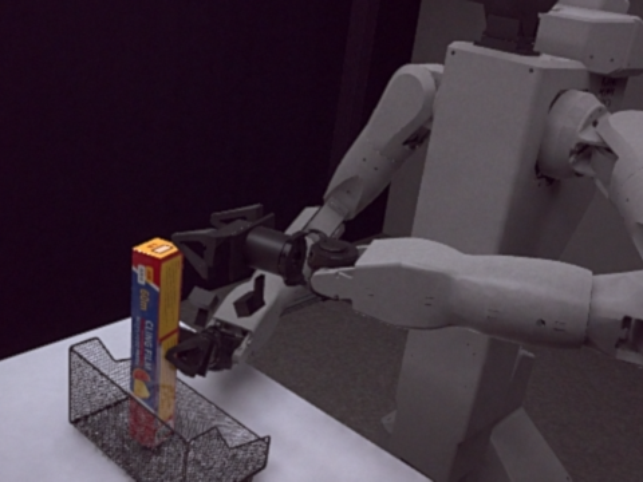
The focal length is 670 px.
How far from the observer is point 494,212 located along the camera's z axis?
44.42 inches

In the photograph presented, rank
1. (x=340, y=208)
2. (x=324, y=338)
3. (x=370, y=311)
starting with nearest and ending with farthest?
(x=370, y=311), (x=340, y=208), (x=324, y=338)

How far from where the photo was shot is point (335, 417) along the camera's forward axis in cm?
233.5

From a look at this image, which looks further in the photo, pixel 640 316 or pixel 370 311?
pixel 370 311

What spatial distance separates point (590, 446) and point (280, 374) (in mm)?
1151

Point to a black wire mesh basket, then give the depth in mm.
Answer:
[186,451], 928 mm

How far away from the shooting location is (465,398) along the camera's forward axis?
1318mm

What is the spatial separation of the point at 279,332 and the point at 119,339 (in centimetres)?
142.9

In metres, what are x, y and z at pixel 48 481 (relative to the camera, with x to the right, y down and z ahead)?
(-0.409, 0.362, 1.038)

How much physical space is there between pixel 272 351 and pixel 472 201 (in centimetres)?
166.8

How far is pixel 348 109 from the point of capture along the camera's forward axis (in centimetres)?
280.7

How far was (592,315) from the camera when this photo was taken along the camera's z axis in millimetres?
740

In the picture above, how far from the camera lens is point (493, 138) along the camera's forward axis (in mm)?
1105

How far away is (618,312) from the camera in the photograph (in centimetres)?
72.7

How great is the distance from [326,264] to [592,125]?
22.87 inches

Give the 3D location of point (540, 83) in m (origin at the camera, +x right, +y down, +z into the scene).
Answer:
(0.344, -0.247, 1.038)

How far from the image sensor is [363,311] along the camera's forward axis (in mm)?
831

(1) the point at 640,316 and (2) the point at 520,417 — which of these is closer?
(1) the point at 640,316
